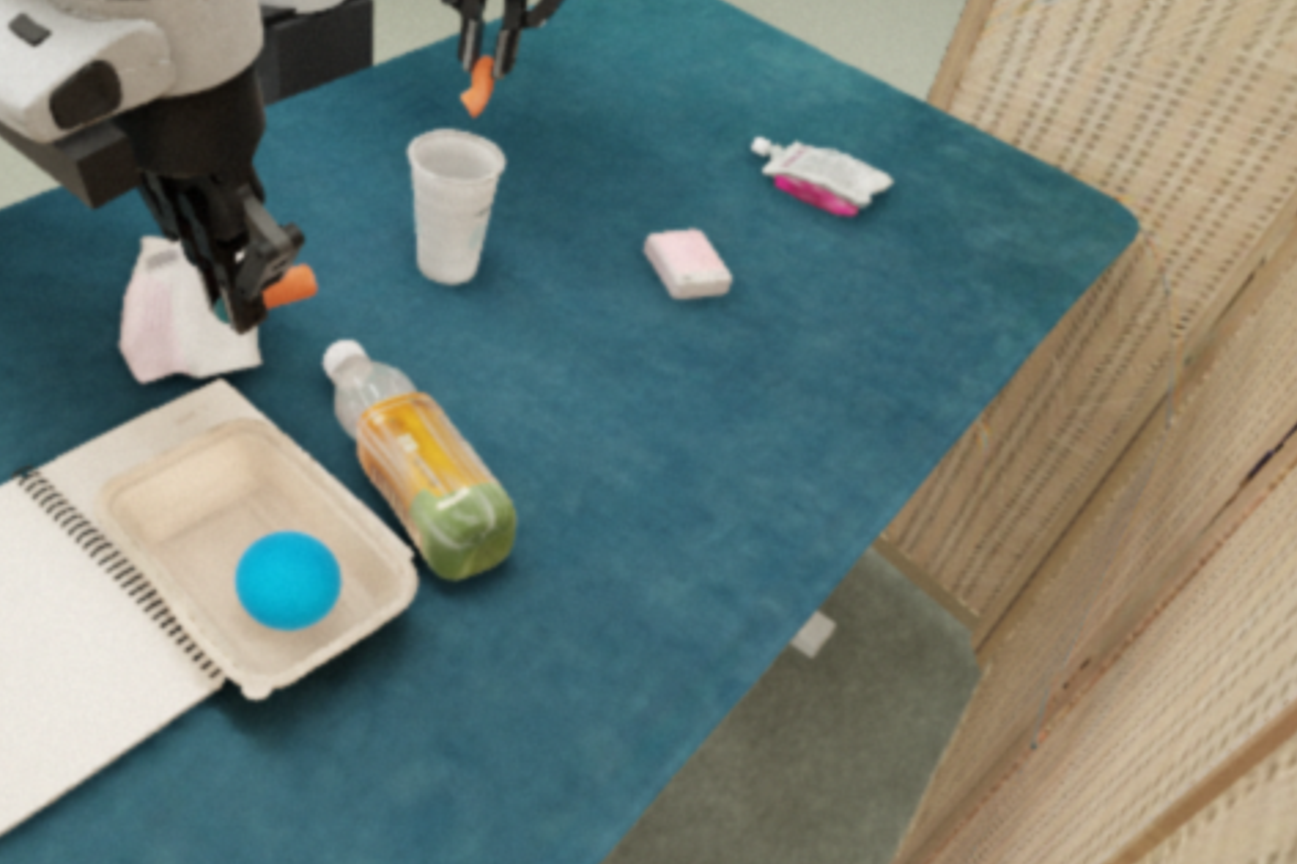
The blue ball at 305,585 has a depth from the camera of 63 centimetres.
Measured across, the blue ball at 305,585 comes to 6 centimetres.
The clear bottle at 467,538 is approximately 7 centimetres in width.
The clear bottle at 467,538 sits 68 centimetres from the camera.
